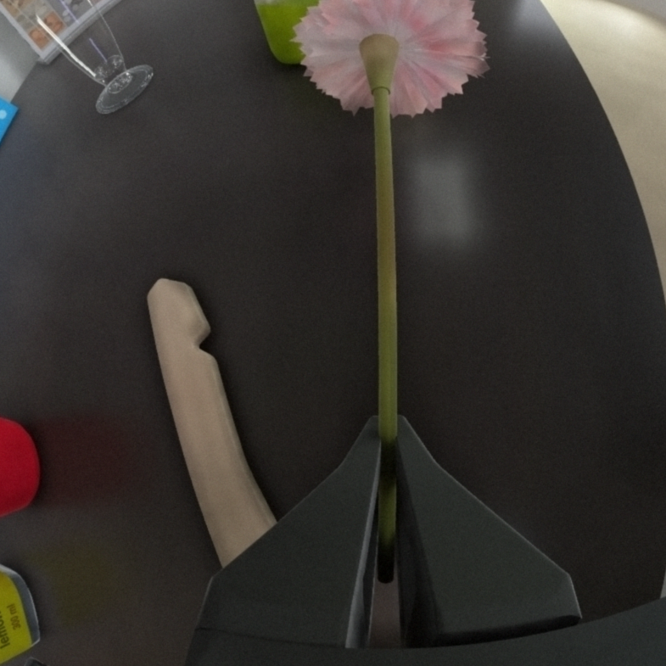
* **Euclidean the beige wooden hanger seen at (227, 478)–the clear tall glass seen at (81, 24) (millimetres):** 289
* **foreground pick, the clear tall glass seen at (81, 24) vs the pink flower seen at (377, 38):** pink flower
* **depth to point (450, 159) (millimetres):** 171
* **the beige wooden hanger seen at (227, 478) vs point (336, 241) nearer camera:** beige wooden hanger seen at (227, 478)
